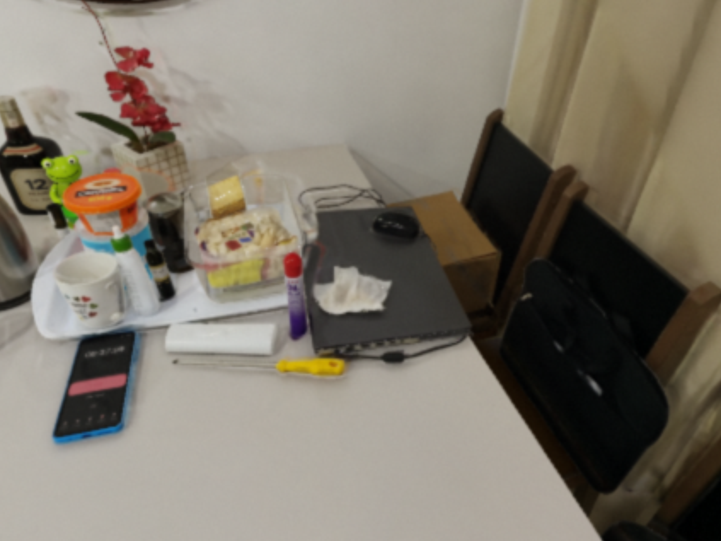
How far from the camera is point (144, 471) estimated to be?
2.081 ft

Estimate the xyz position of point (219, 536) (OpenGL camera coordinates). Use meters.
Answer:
(-0.148, -0.284, -0.575)

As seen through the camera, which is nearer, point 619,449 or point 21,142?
point 619,449

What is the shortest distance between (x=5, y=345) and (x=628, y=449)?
98.7 cm

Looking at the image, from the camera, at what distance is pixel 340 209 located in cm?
108.7

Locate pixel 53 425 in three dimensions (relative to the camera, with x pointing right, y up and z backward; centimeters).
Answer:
(-38.3, -19.4, -68.5)

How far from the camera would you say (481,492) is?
0.60 m

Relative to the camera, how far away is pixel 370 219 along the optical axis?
3.350 feet

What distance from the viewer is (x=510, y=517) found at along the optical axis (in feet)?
1.90

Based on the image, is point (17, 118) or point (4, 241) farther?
point (17, 118)

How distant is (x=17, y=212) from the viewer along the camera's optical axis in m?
1.07

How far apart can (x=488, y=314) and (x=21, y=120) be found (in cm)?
108.5

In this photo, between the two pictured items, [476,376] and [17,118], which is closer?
[476,376]

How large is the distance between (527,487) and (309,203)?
2.335ft

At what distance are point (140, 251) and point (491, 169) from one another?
0.89 meters

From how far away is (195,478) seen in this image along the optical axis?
62.6cm

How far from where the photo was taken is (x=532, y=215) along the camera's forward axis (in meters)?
1.15
